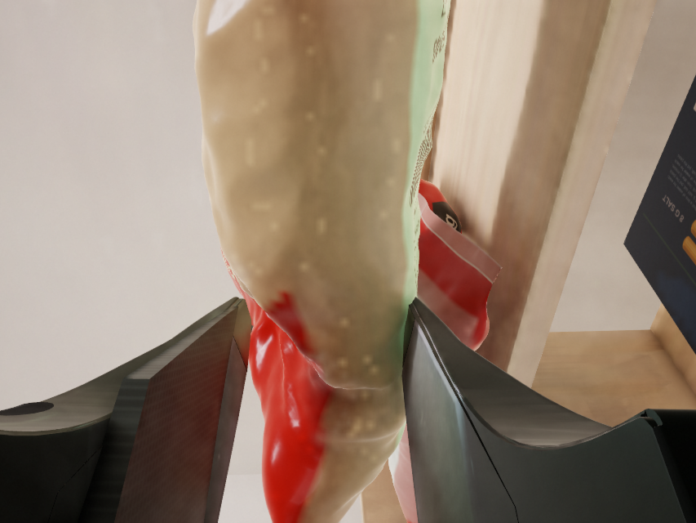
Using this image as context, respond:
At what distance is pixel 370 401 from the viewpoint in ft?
0.463

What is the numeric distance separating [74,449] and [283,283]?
6.3cm

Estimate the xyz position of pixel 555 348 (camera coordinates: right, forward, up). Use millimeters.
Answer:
(179, 515, -75)

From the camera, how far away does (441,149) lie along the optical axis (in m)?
0.383

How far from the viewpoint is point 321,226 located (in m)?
0.114

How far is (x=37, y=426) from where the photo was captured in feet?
0.212

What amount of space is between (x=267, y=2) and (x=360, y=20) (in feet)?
0.048

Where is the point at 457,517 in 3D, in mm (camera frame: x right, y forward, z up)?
(16, 88, -38)

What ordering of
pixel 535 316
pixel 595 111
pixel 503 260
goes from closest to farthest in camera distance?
pixel 595 111 → pixel 535 316 → pixel 503 260

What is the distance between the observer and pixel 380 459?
0.513ft

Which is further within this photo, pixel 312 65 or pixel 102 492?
pixel 312 65

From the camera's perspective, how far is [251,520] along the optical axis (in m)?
0.773

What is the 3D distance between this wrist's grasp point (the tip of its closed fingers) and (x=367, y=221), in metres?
0.033

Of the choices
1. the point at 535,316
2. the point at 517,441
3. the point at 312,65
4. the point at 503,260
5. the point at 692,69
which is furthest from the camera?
the point at 692,69

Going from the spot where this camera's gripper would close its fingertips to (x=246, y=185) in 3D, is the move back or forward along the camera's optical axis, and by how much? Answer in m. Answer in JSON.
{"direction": "back", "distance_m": 0.031}

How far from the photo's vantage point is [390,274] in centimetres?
12.7

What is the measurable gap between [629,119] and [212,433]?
0.554 metres

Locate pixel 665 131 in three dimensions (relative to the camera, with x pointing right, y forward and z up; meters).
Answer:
(0.300, 0.566, 0.123)

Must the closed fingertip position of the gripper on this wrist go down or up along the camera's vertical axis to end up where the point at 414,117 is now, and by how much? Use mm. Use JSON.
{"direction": "up", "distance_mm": 35}

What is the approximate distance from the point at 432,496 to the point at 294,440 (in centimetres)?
5.7

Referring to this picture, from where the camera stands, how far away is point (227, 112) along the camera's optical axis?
0.109 m

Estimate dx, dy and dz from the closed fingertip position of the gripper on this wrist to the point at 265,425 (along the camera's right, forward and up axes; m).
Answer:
(-0.018, 0.025, -0.040)

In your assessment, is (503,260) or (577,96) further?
(503,260)

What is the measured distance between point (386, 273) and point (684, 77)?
532mm

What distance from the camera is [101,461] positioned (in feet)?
0.232

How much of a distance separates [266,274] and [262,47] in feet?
0.154
